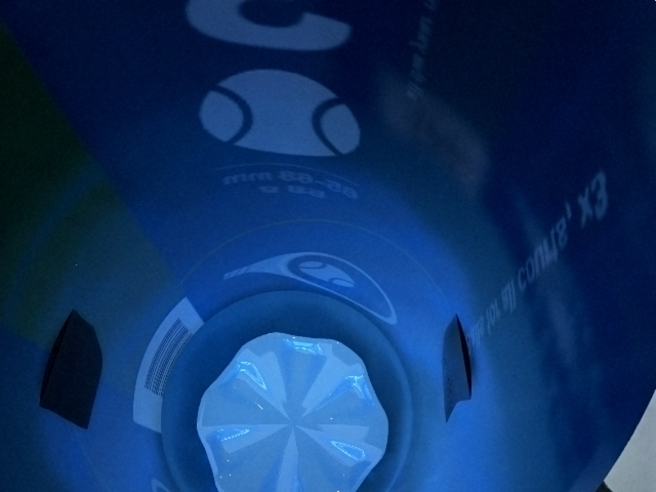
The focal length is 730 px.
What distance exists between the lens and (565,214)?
0.250 feet

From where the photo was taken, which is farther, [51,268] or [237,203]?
[237,203]

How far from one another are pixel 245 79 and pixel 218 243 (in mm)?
69

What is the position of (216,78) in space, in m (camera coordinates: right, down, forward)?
(-0.017, -0.026, 0.113)

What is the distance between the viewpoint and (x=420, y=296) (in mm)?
160

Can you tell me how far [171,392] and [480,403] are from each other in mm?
131

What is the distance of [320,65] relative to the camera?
0.352ft

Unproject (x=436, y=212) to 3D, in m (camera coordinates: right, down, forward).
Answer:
(0.018, -0.006, 0.123)

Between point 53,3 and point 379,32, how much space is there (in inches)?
1.58

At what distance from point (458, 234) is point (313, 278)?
0.097 metres

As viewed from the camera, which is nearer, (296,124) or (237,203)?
(296,124)

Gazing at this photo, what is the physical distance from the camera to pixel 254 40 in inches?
4.11

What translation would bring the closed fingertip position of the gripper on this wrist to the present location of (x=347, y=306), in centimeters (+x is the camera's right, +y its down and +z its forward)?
(1.8, 0.6, 6.7)

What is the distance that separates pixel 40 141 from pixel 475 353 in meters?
0.076

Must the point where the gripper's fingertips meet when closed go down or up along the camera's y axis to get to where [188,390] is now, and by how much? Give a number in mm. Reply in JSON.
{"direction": "down", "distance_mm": 35}

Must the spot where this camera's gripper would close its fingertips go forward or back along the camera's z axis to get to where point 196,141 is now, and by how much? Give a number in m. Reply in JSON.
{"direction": "back", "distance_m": 0.025}

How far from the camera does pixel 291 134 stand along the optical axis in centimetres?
13.0

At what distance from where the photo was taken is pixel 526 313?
0.091m

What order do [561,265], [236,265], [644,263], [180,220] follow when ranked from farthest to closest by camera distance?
1. [236,265]
2. [180,220]
3. [561,265]
4. [644,263]

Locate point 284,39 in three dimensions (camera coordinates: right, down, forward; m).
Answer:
(-0.006, -0.029, 0.103)

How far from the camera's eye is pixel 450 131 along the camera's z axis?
3.96 inches

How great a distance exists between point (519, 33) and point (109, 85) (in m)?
0.060

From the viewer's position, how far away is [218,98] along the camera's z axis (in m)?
0.118

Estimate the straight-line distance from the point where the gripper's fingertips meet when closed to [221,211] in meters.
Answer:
0.023

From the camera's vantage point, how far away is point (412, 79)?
0.099 m

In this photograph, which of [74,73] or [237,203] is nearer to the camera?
[74,73]

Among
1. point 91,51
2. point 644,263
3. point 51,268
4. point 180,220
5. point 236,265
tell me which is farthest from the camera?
point 236,265
